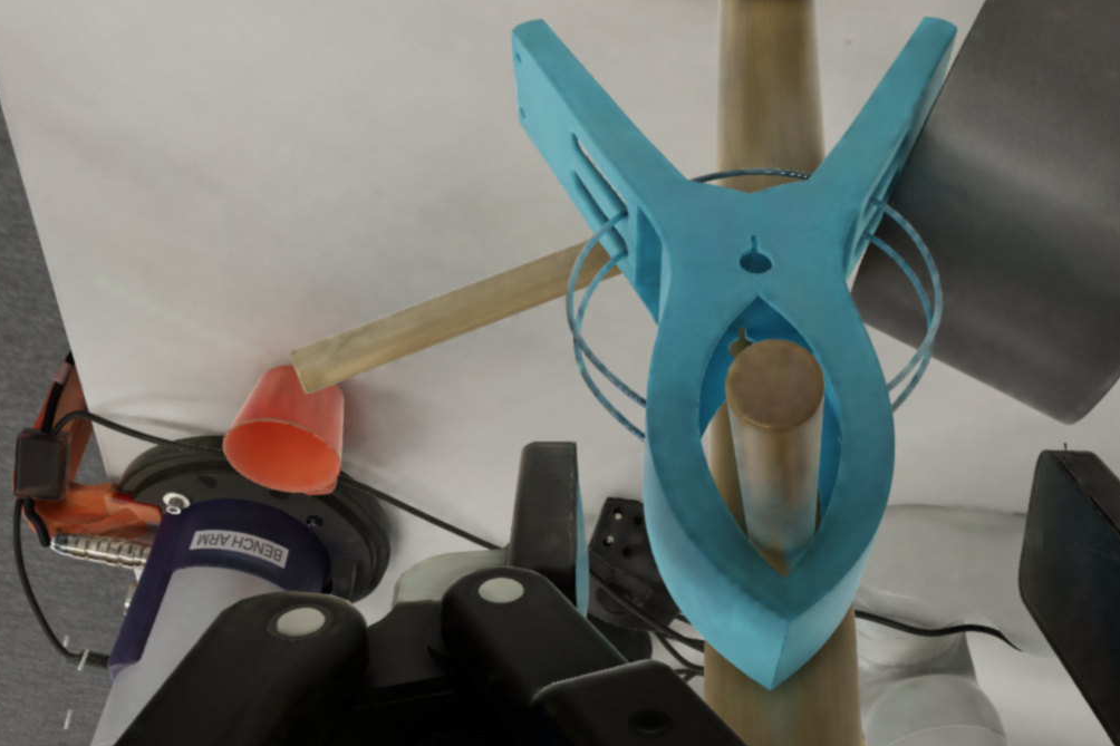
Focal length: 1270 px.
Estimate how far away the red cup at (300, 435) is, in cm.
60.6
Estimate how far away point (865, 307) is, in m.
0.246
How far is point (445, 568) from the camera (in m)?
0.136
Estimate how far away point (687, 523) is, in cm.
16.4
